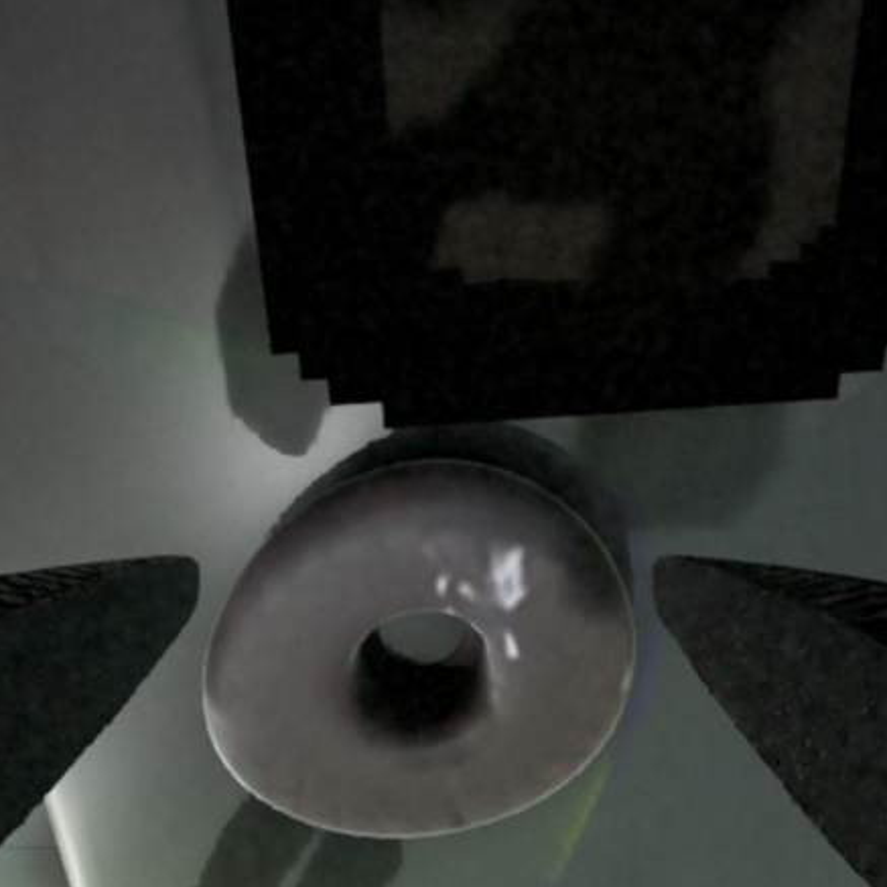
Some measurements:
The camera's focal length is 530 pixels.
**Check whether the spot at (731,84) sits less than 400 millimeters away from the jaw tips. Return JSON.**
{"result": true}

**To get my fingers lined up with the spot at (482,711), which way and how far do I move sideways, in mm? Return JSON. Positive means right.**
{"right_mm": 15}

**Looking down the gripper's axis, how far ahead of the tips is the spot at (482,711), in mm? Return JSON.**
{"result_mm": 14}

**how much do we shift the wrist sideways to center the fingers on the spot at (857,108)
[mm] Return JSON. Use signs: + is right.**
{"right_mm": 178}

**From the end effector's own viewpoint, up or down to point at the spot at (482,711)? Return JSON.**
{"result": "down"}

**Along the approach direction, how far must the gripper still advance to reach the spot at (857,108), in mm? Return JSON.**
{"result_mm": 102}

